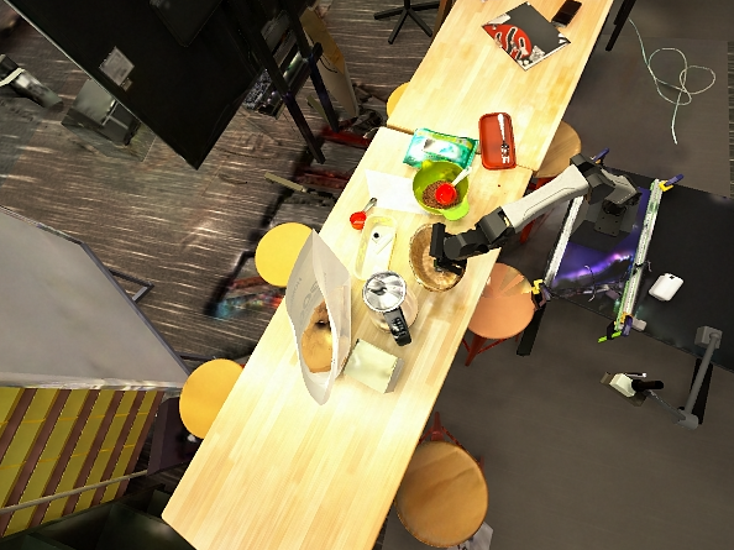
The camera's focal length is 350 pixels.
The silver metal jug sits 35.3 in from the camera.
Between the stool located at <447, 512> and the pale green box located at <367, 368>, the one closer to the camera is the pale green box.
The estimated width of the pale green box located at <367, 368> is 4.0 in.
